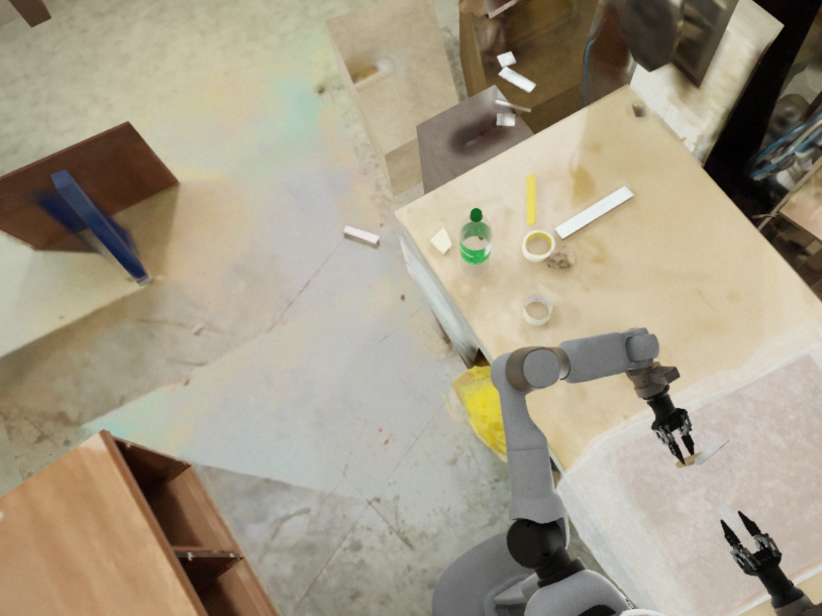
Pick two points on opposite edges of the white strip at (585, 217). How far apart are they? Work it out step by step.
True span ~ 27.8 cm
Opposite edges: (557, 235), (630, 190)
Span in pixels = sqrt((630 - 557)**2 + (235 - 190)**2) = 86 px
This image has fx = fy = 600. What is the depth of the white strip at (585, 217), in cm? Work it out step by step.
Depth = focal length * true span / span in pixels = 600 * 27.8 / 86 = 194.0 cm
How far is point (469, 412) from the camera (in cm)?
224.9
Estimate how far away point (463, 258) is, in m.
1.748
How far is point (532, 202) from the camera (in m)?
1.920
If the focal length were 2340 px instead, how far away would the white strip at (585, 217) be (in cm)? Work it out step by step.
Depth = focal length * true span / span in pixels = 2340 * 27.8 / 86 = 756.4 cm
